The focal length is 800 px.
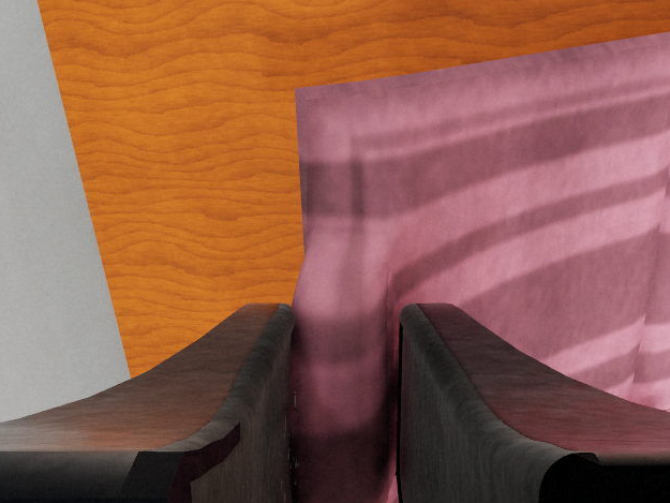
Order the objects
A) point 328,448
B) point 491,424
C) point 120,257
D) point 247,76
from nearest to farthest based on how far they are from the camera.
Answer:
point 491,424
point 328,448
point 247,76
point 120,257

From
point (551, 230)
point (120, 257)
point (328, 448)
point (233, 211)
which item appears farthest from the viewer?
point (120, 257)

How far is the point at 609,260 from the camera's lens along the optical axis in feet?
0.477

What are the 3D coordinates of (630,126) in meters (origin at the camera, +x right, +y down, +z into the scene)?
(0.050, -0.021, 0.135)

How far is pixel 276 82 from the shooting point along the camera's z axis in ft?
0.838

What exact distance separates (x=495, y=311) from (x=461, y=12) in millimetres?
124

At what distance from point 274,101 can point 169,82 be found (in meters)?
0.038

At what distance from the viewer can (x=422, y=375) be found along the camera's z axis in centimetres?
8.2

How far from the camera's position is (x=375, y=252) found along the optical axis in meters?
0.098

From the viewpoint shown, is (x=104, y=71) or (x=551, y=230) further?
(x=104, y=71)

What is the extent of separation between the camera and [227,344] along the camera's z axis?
0.258 ft

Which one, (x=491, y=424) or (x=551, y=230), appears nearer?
(x=491, y=424)

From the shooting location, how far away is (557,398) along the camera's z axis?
0.204 feet

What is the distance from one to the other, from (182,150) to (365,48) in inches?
2.97

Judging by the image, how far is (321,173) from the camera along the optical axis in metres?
0.103

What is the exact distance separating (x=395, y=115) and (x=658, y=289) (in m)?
0.081

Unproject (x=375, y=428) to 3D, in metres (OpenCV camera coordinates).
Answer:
(0.005, 0.021, 0.095)

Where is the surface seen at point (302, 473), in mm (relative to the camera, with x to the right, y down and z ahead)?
(-4, 26, 94)

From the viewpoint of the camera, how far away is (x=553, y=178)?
12.9 cm

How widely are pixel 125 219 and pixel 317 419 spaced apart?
0.220m

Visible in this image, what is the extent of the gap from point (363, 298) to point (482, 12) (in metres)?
0.155

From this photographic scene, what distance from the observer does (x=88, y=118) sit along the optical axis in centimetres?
28.5
